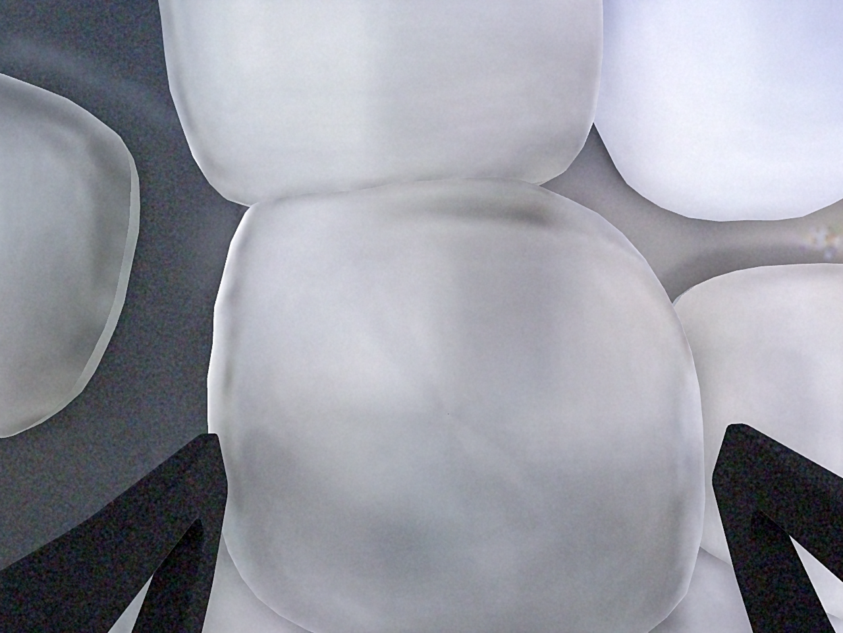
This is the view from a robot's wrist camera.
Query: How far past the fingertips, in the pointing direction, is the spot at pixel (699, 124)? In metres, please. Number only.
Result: 0.066
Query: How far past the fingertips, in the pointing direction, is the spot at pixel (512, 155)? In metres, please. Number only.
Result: 0.039
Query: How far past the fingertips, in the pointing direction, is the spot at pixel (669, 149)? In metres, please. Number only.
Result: 0.067
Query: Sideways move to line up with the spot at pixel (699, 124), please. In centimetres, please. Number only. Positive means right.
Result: +5.5
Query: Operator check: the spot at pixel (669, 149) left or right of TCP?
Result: right
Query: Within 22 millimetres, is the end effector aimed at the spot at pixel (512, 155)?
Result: nope
